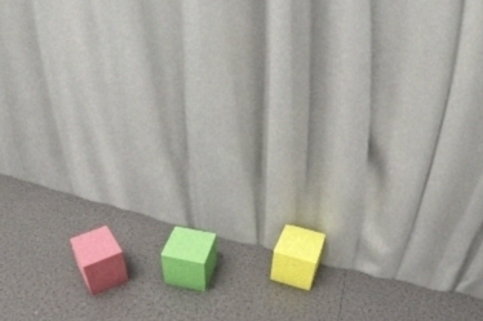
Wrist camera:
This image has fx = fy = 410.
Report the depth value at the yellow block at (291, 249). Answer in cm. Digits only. 48.8
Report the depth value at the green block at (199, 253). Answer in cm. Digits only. 48.1
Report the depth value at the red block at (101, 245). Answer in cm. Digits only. 48.3
